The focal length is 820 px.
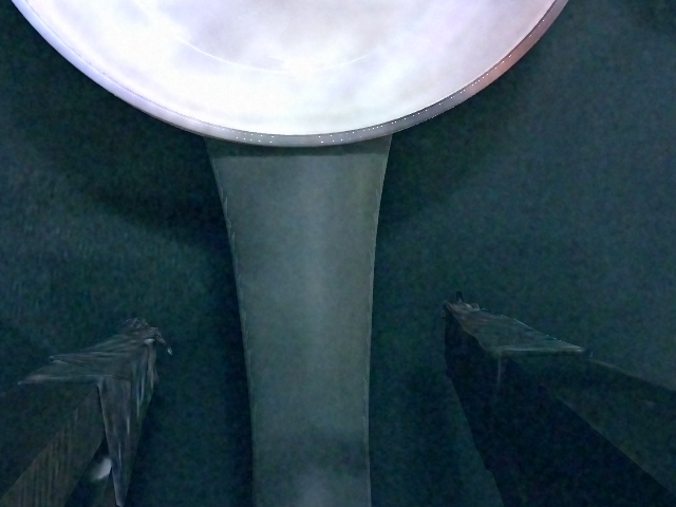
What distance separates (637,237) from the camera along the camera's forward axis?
17.7 cm

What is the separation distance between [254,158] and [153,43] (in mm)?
40

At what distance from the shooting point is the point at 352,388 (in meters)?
0.138

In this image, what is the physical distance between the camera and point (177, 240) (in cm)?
16.9

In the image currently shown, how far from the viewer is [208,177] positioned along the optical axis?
0.559ft

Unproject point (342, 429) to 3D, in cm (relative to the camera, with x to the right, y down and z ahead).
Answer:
(0.1, 2.9, 13.6)

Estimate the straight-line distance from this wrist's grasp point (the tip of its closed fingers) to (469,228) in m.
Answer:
0.044

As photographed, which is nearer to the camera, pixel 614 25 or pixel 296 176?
pixel 296 176

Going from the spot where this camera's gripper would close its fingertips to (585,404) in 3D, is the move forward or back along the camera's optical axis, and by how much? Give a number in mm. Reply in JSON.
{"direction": "back", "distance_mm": 49}

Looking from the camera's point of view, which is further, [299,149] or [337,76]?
[337,76]

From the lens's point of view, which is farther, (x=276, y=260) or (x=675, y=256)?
(x=675, y=256)

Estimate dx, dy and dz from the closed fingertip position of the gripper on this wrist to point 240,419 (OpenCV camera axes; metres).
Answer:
(-0.014, 0.021, 0.017)

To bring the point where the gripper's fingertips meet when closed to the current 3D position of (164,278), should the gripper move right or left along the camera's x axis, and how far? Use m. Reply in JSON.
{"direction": "left", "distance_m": 0.030}

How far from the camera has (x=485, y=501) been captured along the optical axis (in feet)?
0.566

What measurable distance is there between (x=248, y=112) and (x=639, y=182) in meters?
0.085

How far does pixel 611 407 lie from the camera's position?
0.102m

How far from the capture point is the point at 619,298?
0.578 feet

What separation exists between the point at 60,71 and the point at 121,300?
0.160 feet

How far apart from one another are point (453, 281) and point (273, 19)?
66 millimetres

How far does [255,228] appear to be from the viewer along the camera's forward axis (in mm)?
142

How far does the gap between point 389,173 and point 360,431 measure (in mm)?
59

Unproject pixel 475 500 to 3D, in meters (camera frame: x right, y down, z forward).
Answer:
(0.029, 0.052, 0.172)

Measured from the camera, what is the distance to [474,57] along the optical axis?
0.526ft

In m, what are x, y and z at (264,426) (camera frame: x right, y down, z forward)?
(-0.012, 0.029, 0.136)

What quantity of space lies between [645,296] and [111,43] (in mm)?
122
